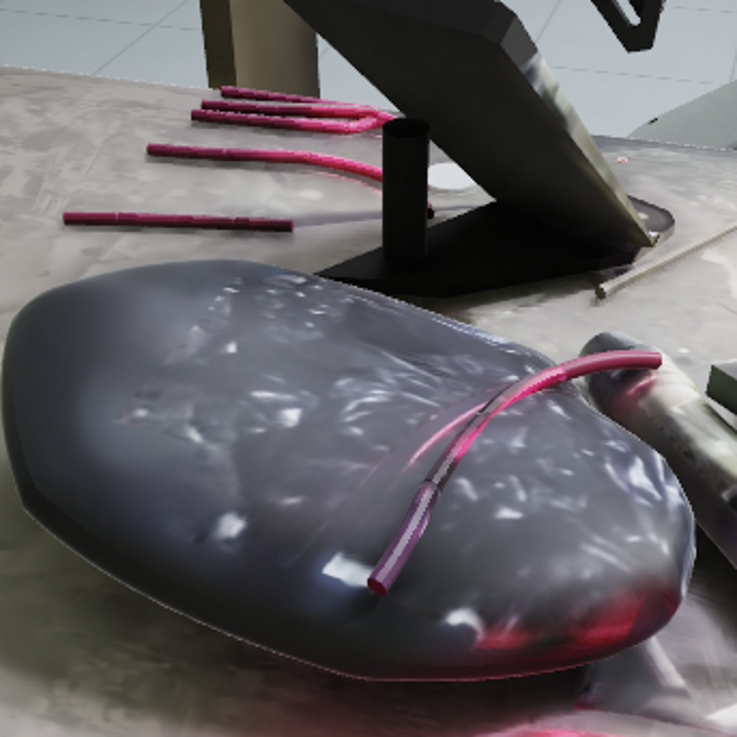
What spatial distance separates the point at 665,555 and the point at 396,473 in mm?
75

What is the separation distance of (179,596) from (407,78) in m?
0.222

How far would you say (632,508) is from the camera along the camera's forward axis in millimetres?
331

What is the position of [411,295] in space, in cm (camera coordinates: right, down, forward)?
(1.7, -2.9, 48.4)

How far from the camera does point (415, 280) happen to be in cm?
48.1

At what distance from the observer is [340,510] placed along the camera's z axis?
1.065ft

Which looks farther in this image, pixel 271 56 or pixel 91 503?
pixel 271 56

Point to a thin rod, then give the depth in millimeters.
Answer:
(675,254), 498 millimeters

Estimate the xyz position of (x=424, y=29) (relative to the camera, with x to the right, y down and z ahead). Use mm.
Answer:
(18, -110, 401)

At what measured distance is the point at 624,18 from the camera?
2.206 feet

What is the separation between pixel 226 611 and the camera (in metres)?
0.312

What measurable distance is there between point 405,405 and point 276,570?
7.2 cm

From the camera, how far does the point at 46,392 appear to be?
1.183ft

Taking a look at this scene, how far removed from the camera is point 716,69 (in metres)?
2.434

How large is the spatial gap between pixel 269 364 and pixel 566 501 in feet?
0.336

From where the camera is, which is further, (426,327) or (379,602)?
(426,327)

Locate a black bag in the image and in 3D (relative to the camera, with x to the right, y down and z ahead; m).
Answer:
[230,441], at (-0.038, 0.020, 0.343)

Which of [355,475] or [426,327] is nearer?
[355,475]

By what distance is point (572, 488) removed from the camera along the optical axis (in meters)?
0.333

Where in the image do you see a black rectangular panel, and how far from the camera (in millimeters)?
(443, 52), 411 millimeters
